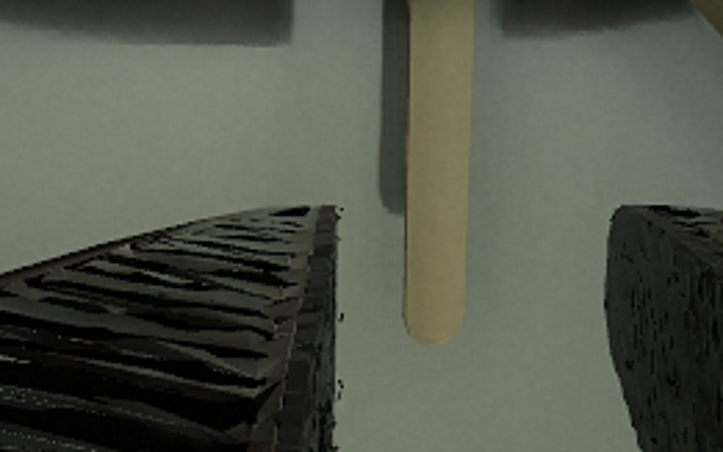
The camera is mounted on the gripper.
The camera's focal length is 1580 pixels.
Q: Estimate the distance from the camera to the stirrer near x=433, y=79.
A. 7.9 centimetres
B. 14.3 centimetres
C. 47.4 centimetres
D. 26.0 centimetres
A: B
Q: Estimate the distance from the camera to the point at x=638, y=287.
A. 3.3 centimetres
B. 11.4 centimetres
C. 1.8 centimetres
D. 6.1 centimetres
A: B
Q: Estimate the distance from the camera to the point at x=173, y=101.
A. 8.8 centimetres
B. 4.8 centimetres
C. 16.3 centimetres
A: C
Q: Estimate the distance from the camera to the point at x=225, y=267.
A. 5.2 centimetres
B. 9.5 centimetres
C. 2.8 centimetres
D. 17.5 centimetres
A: B
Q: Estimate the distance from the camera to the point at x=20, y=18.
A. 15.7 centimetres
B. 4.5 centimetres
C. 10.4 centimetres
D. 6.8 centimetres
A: A
